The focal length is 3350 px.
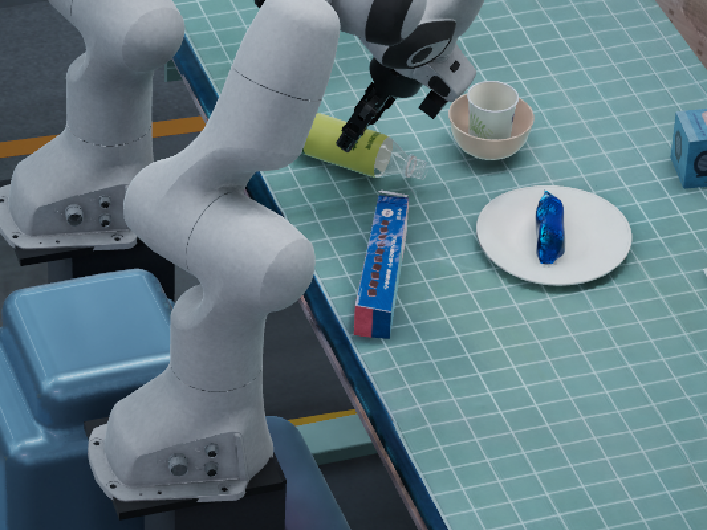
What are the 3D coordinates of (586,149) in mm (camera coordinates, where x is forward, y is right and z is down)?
(4594, 320, -159)

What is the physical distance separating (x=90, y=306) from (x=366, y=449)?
104.4 cm

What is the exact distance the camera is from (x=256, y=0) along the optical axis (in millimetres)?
3849

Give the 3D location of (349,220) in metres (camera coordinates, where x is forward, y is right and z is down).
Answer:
(4.446, -0.005, -0.059)

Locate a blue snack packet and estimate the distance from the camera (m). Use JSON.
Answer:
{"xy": [548, 232], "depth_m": 4.385}

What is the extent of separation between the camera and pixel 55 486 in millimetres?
4183

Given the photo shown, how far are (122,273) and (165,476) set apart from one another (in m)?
0.387

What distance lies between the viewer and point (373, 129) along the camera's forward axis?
460.5cm

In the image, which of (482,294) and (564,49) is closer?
(482,294)

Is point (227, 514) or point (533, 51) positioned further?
point (533, 51)

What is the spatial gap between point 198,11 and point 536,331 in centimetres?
83.5

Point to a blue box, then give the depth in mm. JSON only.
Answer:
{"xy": [706, 135], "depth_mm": 4493}

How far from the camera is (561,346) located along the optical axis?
13.984 ft

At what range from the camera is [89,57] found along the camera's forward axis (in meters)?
4.214

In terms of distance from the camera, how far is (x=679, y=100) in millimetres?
4692

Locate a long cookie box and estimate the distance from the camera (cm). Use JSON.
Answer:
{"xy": [385, 264], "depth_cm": 429.5}

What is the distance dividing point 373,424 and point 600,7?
3.209 feet

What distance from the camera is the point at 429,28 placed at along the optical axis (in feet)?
13.828

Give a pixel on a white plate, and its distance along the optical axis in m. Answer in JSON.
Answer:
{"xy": [600, 219], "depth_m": 4.456}

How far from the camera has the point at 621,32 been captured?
15.804ft

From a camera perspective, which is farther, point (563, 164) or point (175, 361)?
point (563, 164)
